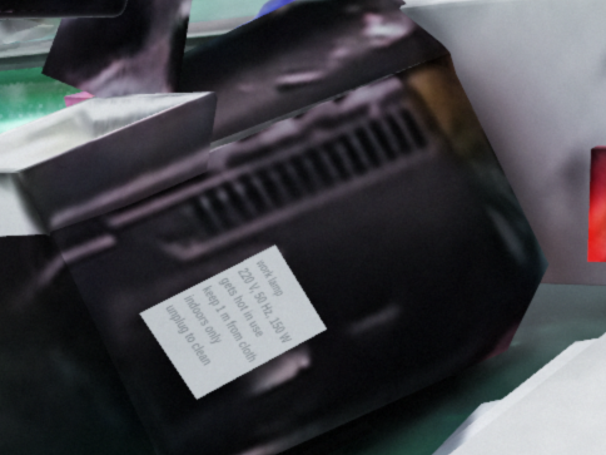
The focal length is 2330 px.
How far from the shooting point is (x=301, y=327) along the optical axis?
653 millimetres

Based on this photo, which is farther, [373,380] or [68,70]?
[68,70]

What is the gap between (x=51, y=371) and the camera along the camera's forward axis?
66.3 centimetres

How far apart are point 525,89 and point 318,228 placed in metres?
0.080

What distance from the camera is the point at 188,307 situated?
2.112 ft

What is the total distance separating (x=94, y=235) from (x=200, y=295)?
0.119 ft

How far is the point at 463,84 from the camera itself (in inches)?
28.81

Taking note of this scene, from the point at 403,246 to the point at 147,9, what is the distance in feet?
0.352

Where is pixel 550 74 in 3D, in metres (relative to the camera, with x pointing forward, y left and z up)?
(0.699, -0.074, 0.046)

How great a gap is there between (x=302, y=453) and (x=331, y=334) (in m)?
0.035

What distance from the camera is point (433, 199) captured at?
0.710 m

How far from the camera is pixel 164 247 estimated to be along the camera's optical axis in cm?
66.5

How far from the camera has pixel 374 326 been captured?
0.683 meters

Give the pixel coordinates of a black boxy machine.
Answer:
[352, 188]

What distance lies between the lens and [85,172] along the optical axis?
0.653 metres

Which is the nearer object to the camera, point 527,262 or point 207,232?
point 207,232

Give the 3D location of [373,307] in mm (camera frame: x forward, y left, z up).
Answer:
(686, -21, -24)

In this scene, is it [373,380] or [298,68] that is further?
[298,68]
